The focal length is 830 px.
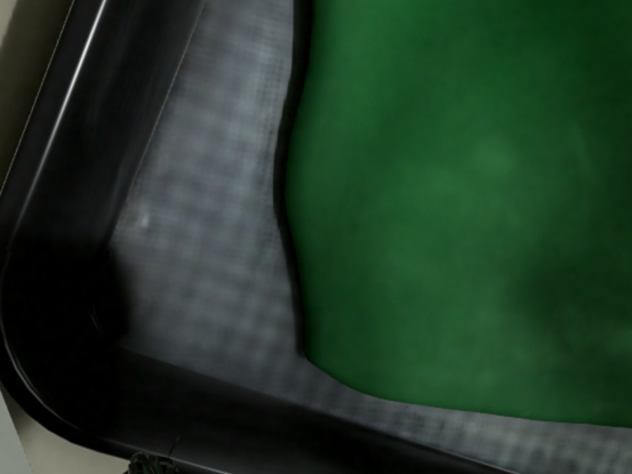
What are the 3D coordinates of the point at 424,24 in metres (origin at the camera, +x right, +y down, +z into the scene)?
(0.021, -0.041, 0.162)

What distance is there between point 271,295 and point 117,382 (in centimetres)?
3.5

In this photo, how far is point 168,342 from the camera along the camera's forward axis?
0.166 metres

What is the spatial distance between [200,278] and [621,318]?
0.094 m

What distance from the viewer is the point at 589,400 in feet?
0.617

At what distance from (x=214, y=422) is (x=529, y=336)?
0.070 metres

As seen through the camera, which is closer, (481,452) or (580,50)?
(580,50)

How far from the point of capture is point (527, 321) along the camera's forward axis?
0.179 meters

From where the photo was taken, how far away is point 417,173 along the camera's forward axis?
0.167m

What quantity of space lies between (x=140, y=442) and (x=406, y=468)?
0.199 ft

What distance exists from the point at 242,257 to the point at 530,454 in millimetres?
86

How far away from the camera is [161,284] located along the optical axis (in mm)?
164

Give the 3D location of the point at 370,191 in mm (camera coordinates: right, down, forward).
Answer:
(11, -9, 164)

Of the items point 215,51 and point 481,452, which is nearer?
point 215,51

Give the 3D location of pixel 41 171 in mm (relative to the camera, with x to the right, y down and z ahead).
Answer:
(-46, -11, 138)

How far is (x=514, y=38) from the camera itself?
16.8cm

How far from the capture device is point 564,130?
173 millimetres

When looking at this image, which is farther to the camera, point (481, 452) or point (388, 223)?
point (481, 452)

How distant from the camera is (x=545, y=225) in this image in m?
0.176

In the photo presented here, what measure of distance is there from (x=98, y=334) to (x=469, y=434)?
87 mm

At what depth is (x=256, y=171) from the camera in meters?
0.165
